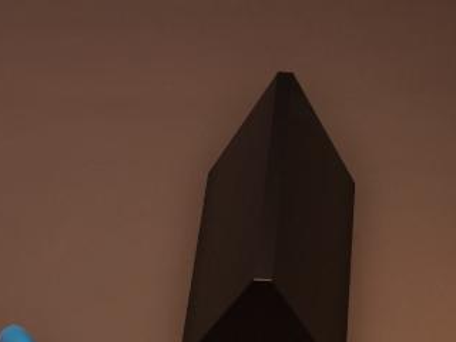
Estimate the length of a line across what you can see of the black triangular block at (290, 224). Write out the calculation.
Actual span ~ 3.1 cm
Edges: (201, 216), (351, 230)
Span in the image = sqrt((351 - 201)**2 + (230 - 216)**2) = 151 px
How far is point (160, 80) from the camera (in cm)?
25.6
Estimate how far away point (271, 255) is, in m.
0.183
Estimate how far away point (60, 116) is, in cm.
25.2
